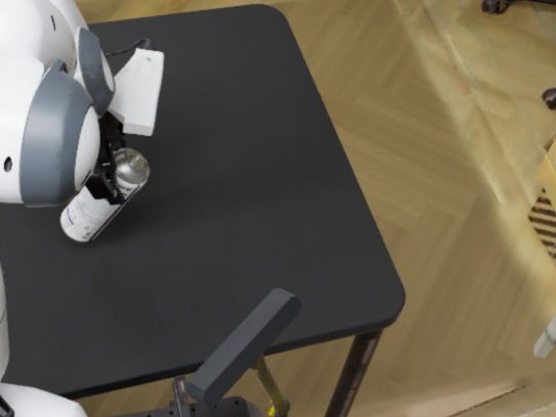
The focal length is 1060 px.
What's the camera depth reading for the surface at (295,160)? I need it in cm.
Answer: 174 cm
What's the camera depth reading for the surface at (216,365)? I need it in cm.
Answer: 121 cm
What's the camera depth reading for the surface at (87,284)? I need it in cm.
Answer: 155 cm
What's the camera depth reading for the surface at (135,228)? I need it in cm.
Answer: 162 cm
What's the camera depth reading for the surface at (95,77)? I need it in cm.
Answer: 118 cm
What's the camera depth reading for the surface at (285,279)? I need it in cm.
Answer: 160 cm
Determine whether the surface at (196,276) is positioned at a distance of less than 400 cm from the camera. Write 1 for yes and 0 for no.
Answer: 1
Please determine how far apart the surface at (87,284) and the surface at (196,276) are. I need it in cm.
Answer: 16 cm
